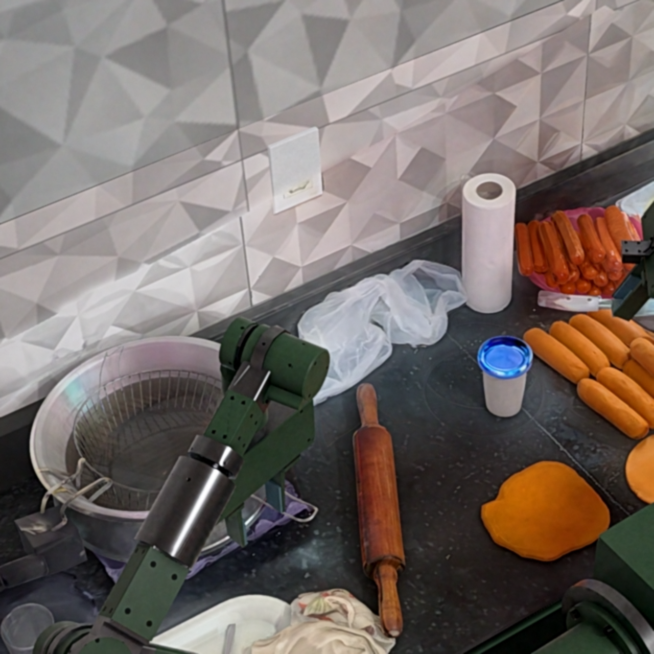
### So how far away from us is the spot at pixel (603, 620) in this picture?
1.51 meters.

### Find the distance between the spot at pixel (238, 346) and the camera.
1.41 meters.

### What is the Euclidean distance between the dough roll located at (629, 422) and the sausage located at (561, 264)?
0.30 meters.

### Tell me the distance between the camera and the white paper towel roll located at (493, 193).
2.15 meters.

